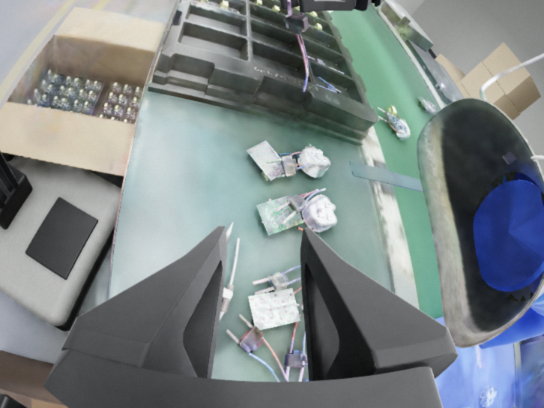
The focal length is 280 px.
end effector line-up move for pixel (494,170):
Right: 0.177 meters and up: 0.007 meters
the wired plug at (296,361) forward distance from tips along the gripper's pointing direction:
0.027 meters
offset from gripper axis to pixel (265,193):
Right: 0.001 meters and down: 0.091 meters
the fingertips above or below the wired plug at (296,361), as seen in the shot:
Above
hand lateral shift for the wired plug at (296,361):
Right: 0.034 meters
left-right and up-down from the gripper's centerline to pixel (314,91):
Right: 0.067 meters and up: 0.003 meters
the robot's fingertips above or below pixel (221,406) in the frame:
Above
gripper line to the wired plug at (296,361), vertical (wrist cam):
Down: 0.184 meters
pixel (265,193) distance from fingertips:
0.206 meters
